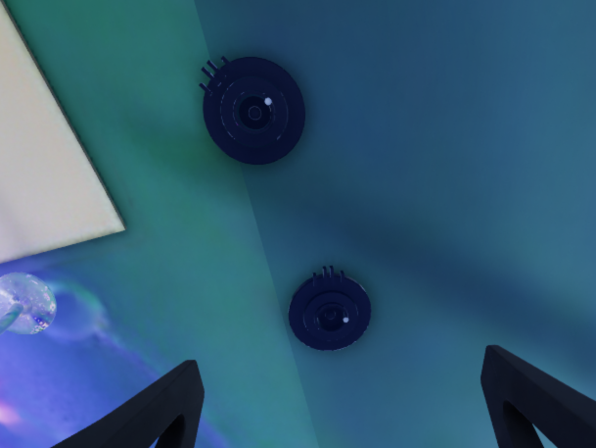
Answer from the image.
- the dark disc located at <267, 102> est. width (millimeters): 54
